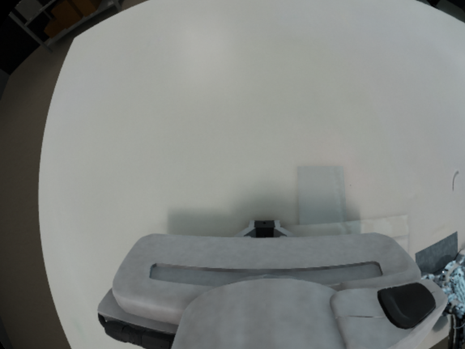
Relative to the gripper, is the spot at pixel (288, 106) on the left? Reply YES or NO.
NO
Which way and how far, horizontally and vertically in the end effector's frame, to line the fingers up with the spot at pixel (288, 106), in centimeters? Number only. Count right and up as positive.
[2.9, 11.8]
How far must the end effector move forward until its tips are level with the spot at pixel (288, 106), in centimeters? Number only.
5.7
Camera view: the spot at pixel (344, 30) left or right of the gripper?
right
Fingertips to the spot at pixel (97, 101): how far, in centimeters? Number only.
29.8
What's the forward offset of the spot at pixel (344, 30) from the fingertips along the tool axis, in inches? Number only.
4.8
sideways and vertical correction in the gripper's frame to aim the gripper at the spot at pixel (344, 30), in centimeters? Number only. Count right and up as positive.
[12.9, 25.9]
